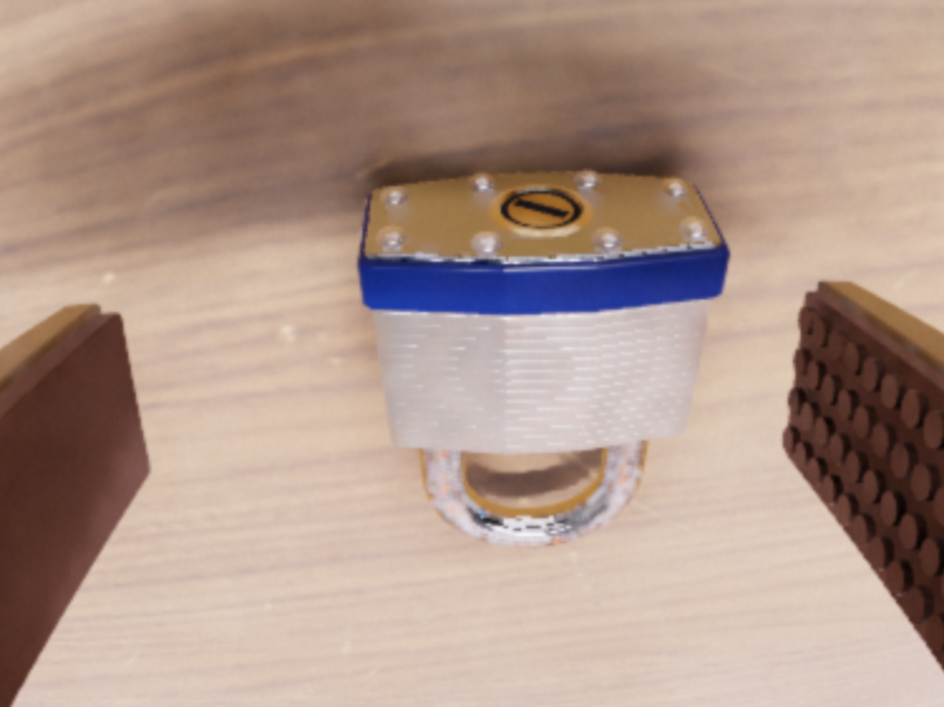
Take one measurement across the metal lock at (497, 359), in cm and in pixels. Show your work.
Physical size ≈ 4.7 cm
Edges: (380, 359), (699, 359)
Apparent size = 699 − 380 = 319 px
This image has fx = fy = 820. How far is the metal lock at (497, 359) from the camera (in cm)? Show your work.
Distance from the camera = focal length × physical size ÷ apparent size = 820 × 4.7 ÷ 319 = 12.1 cm
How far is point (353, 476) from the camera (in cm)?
17.2
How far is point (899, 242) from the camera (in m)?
0.13
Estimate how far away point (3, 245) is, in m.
0.13
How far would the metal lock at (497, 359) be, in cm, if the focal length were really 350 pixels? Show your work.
Distance from the camera = focal length × physical size ÷ apparent size = 350 × 4.7 ÷ 319 = 5.2 cm
